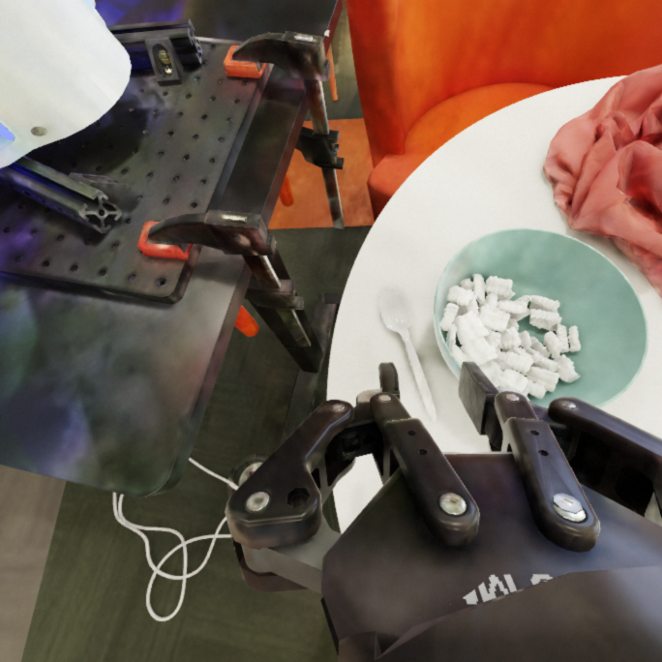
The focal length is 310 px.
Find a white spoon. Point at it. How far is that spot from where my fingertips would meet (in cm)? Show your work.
Where the fingertips would meet: at (429, 376), depth ≈ 17.0 cm
White spoon: at (398, 307), depth ≈ 33.4 cm
Ahead = object depth − fingertip depth = 33.4 − 17.0 = 16.4 cm
Right of the fingertips ≈ 0.5 cm
Down from the fingertips ≈ -6.3 cm
Distance = √(ahead² + right² + down²) = √(16.4² + 0.5² + (-6.3)²) = 17.6 cm
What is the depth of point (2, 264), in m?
0.257
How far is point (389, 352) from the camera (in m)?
0.323
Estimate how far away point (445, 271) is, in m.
0.274
